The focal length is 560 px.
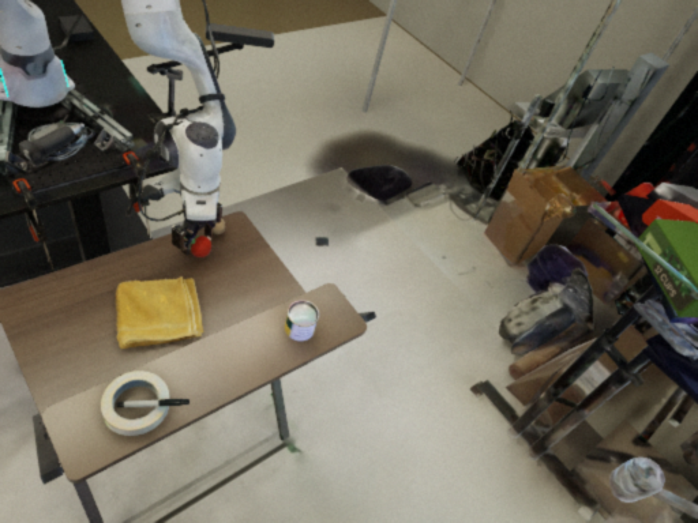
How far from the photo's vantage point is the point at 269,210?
2.564 meters

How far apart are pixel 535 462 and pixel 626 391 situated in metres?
0.589

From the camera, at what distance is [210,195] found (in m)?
1.238

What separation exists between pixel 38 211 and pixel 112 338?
3.269 feet

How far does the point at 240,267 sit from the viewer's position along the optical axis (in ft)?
4.650

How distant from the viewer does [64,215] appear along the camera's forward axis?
6.454 feet

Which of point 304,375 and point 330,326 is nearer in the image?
point 330,326

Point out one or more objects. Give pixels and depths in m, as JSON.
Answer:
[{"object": "corn can", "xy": [304, 316], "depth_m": 1.143}, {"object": "yellow towel", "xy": [146, 323], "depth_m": 1.240}, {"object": "cream tape roll", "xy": [132, 379], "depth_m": 1.003}]

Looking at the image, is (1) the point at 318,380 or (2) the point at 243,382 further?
(1) the point at 318,380

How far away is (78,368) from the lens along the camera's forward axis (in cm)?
115.5

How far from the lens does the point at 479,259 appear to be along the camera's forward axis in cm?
263.6

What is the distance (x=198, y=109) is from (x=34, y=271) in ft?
3.503

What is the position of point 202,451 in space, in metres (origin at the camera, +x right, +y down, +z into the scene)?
(-0.473, 0.614, 1.798)

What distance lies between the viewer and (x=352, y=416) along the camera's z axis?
6.511ft

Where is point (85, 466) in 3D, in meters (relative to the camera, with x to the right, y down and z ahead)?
(-0.434, 0.337, 0.916)

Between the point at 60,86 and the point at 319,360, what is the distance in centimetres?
123.5

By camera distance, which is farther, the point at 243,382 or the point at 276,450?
the point at 276,450

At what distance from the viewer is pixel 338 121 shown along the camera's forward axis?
3.124m
